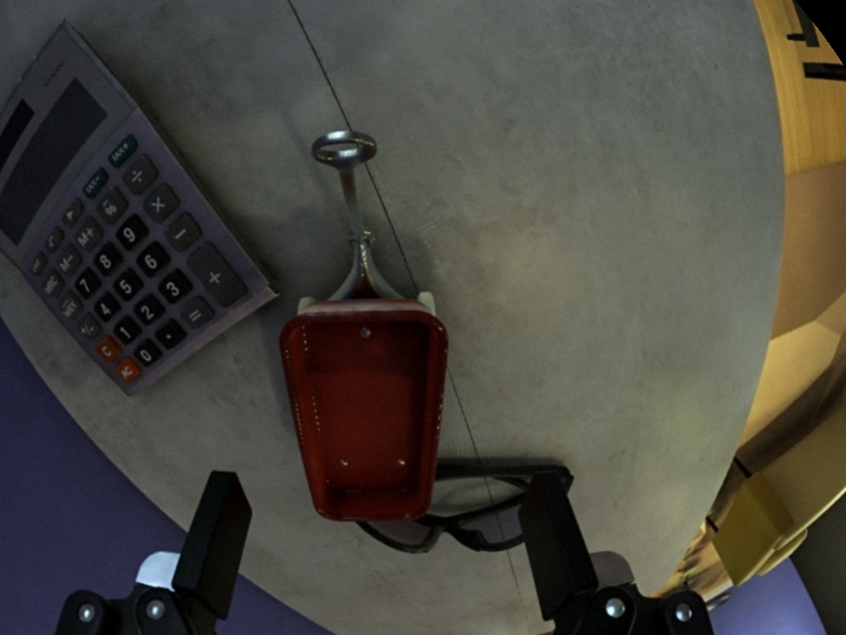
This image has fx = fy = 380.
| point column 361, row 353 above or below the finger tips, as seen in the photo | above |
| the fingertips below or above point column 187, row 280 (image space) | below |
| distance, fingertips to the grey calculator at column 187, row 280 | 98 millimeters |
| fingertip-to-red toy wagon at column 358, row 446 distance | 44 millimeters |
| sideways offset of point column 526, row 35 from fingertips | 49 millimeters right |
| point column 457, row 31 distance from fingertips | 146 millimeters |
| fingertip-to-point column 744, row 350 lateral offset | 229 millimeters right |
